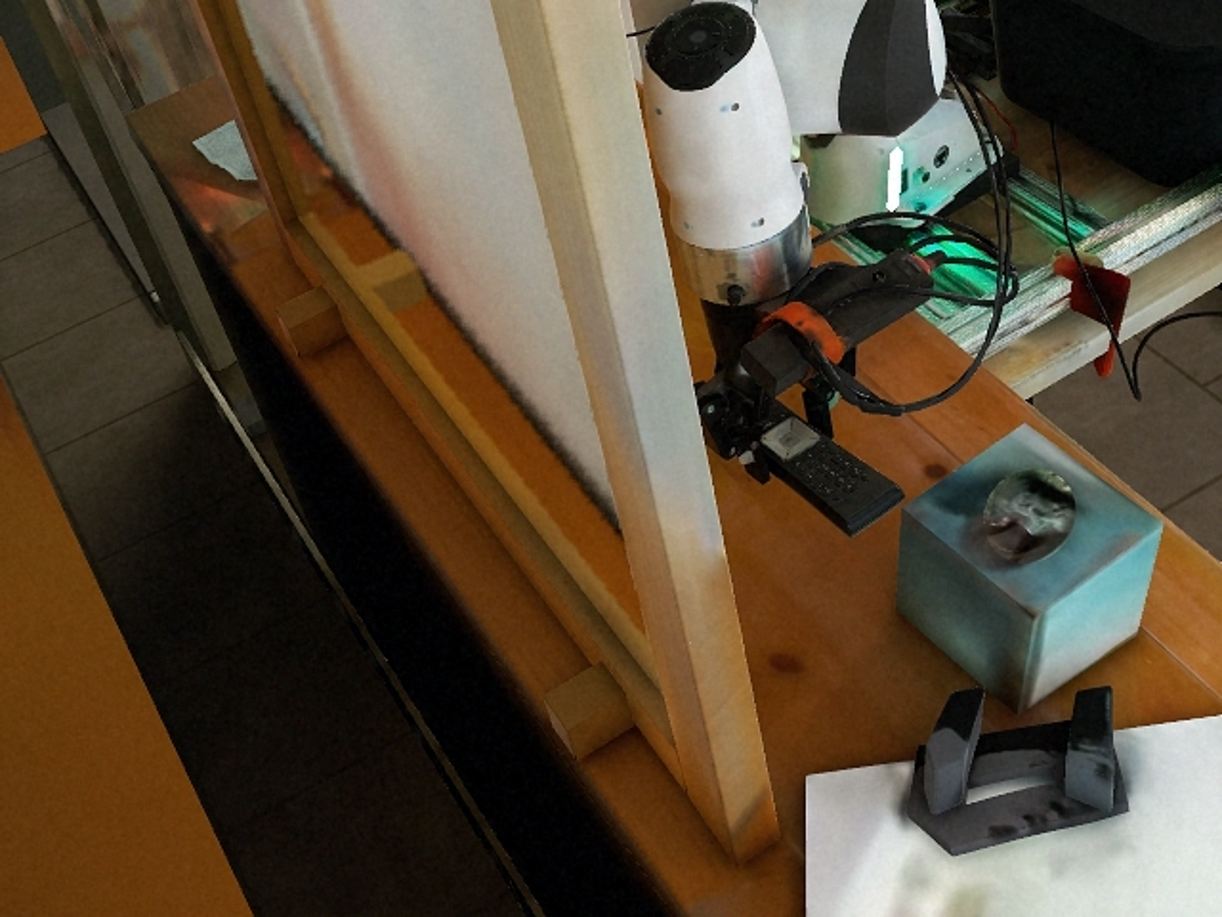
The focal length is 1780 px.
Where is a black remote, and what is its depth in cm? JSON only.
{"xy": [863, 488], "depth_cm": 124.3}
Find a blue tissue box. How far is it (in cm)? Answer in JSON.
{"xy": [995, 568], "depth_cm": 122.1}
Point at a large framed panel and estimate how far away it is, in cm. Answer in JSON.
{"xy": [516, 138], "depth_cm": 95.9}
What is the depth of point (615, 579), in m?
1.249
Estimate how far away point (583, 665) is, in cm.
139.2
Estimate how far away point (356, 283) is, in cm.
165.9
